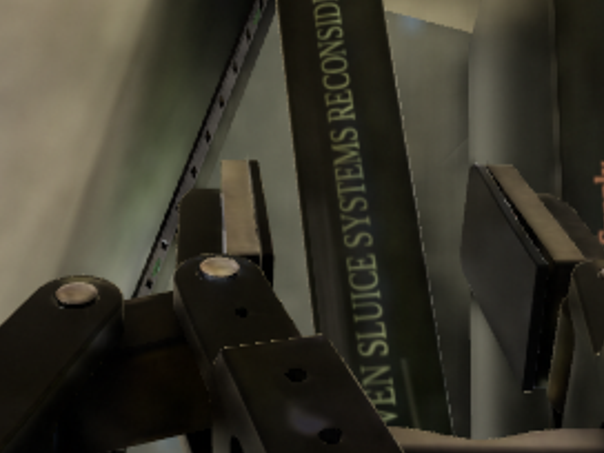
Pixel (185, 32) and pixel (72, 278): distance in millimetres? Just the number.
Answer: 162
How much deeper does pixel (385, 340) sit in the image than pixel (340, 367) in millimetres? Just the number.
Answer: 88
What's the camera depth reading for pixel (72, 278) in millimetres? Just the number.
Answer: 118
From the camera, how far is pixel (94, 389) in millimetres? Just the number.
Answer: 114
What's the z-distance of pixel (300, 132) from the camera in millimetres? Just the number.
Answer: 197
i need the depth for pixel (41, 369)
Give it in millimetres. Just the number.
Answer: 100
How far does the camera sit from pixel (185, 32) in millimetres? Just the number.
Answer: 266
